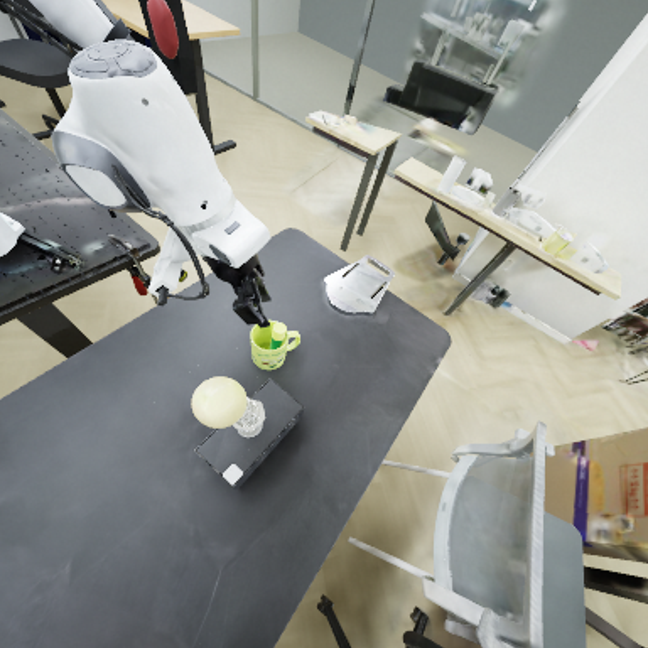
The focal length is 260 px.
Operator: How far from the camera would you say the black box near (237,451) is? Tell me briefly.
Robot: Seen from the camera, the black box near (237,451) lies at a depth of 44.8 centimeters.
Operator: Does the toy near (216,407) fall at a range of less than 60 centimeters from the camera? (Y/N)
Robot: Y
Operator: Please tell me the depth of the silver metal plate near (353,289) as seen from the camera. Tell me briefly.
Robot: In this image, the depth of the silver metal plate near (353,289) is roughly 85.8 centimeters.
